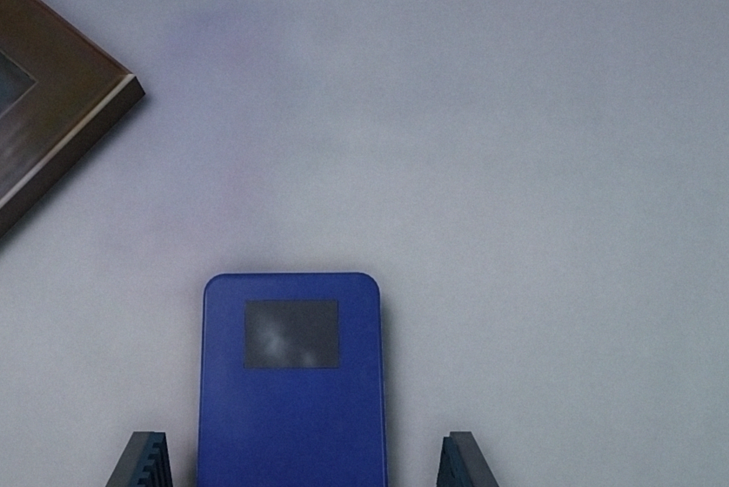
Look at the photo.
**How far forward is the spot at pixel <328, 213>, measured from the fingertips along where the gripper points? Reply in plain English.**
Still 6.6 centimeters.

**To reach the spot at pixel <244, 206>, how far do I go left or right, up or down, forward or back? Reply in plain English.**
Move the gripper 2.2 centimeters left, 5.7 centimeters up and 6.8 centimeters forward.

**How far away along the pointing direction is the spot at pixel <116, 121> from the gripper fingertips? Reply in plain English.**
Around 8.6 centimeters to go.

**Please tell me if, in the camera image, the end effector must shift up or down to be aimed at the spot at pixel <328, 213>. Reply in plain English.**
Go up to aim at the spot at pixel <328, 213>.

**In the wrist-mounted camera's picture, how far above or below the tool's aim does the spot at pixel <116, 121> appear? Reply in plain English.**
Jog 8.6 centimeters up.

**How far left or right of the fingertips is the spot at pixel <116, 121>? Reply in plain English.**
Should be 7.1 centimeters left.

